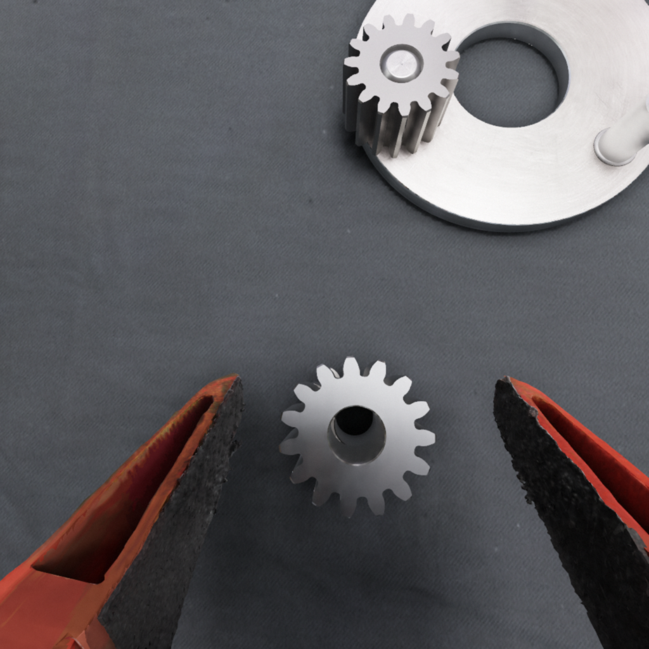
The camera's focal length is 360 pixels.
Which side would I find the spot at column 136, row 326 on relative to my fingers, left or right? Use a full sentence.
For alignment with the spot at column 136, row 326, the direction of travel is left.

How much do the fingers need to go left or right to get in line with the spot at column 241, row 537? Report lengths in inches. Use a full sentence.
Taken left-right from the claw, the spot at column 241, row 537 is located 1.7 inches to the left.

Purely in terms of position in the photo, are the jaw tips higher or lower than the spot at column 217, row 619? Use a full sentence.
In the photo, the jaw tips appear higher than the spot at column 217, row 619.

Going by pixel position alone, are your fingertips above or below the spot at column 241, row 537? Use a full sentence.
The fingertips appear above the spot at column 241, row 537 in the image.

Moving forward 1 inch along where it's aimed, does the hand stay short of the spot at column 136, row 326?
Yep.

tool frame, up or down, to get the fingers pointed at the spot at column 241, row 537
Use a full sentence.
For pointing at the spot at column 241, row 537, the required vertical shift in the tool frame is down.

